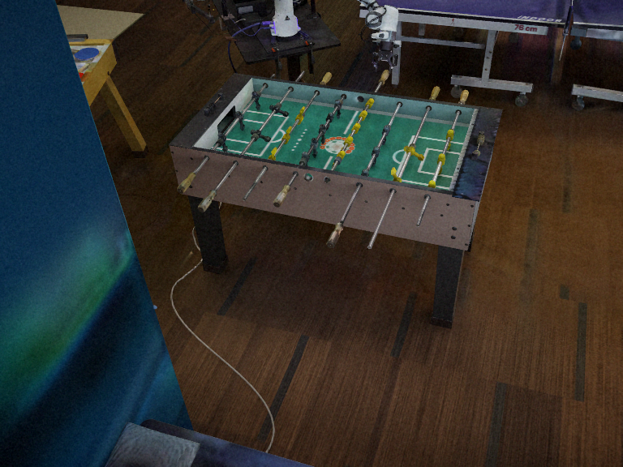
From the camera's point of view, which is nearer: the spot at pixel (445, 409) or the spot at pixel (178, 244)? The spot at pixel (445, 409).
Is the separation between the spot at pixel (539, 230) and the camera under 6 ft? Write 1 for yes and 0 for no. 0
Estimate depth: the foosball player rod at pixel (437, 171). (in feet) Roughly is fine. The foosball player rod at pixel (437, 171) sits about 9 ft away.
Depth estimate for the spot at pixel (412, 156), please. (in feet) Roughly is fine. Close to 10 ft.
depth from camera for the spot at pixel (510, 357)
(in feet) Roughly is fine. It's about 10 ft away.
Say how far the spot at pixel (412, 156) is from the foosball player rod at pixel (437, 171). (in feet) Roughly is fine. Roughly 1 ft.
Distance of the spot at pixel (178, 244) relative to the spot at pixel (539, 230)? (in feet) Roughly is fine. Around 7 ft, point to point.
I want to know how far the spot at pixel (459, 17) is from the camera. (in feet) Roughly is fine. I'd estimate 14 ft.
